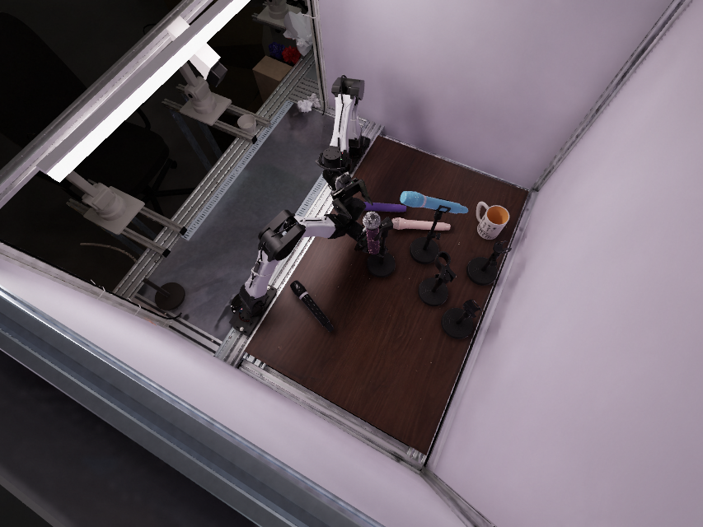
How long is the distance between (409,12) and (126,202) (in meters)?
1.309

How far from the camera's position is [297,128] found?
166.6 cm

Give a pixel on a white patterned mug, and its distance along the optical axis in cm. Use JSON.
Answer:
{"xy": [485, 230], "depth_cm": 136.5}

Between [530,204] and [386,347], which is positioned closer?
[386,347]

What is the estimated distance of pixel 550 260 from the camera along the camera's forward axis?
37.44 inches

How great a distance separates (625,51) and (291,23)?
53.72 inches

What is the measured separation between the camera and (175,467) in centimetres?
22.0

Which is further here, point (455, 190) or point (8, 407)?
point (455, 190)

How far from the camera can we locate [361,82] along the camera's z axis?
1173mm

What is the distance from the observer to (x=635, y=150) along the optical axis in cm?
74.7

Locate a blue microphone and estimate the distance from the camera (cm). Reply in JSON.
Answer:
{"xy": [407, 199], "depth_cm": 102.2}

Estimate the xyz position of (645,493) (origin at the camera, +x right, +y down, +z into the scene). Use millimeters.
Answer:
(290, 227, 350)

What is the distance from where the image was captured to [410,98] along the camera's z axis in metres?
1.459

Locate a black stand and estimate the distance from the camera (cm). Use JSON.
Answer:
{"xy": [388, 266], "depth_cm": 135.9}

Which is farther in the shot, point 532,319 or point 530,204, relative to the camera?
point 530,204

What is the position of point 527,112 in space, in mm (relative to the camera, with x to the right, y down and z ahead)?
(632, -543, 1273)

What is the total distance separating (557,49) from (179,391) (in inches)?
51.53

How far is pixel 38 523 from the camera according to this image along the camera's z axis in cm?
107.9

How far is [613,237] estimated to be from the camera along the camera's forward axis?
66.3 cm

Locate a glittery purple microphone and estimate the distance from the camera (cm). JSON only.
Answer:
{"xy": [371, 221], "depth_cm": 99.7}

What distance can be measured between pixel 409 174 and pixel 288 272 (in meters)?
0.678
